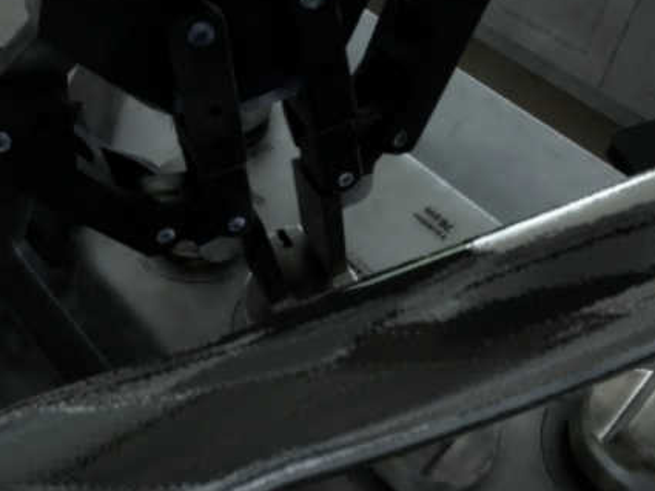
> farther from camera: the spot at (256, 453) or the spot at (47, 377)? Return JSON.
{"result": "spot at (47, 377)"}
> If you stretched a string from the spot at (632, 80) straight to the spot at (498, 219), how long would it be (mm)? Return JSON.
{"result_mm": 1305}
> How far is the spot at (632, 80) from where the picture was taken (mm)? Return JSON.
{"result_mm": 1401}
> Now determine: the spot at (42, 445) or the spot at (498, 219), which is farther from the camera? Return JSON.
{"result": "spot at (498, 219)"}
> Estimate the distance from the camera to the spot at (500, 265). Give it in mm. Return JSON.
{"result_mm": 82}
